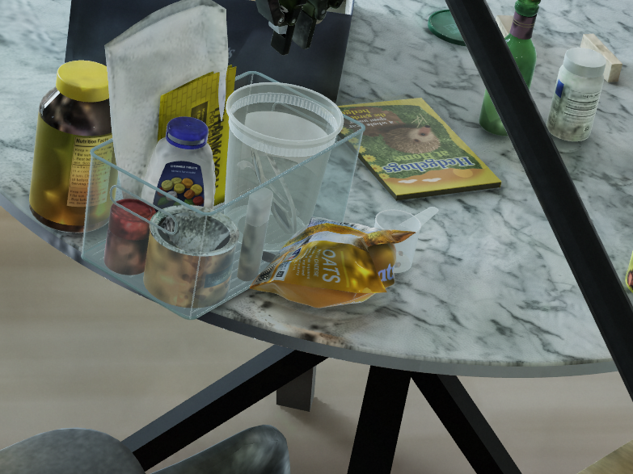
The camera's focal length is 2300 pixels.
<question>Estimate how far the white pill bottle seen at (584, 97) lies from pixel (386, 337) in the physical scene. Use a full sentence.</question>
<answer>Taking depth into account, pixel (386, 337) and the white pill bottle seen at (584, 97) are 0.49 m apart.</answer>
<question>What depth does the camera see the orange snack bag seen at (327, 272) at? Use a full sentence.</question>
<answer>The camera is separated from the orange snack bag seen at (327, 272) by 2.18 m.</answer>
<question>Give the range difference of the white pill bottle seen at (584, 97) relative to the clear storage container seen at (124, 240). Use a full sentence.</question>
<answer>Measured from the camera, the white pill bottle seen at (584, 97) sits behind the clear storage container seen at (124, 240) by 0.37 m.</answer>
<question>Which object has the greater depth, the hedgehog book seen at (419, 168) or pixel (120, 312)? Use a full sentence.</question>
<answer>Seen from the camera, of the hedgehog book seen at (419, 168) and pixel (120, 312) the further one is pixel (120, 312).</answer>
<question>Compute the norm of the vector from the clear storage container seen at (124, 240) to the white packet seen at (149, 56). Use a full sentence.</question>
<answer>The direct distance between the clear storage container seen at (124, 240) and the white packet seen at (149, 56) works out to 0.18 m.</answer>
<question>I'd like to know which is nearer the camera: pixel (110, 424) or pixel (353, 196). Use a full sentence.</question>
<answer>Of pixel (110, 424) and pixel (353, 196), nearest the camera position is pixel (353, 196).</answer>
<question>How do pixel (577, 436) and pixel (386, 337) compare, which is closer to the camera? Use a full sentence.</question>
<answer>Between pixel (577, 436) and pixel (386, 337), the lens is nearest to pixel (386, 337).</answer>
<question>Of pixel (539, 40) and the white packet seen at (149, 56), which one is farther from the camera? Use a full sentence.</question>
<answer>Of the white packet seen at (149, 56) and pixel (539, 40), the camera is farther from pixel (539, 40).</answer>
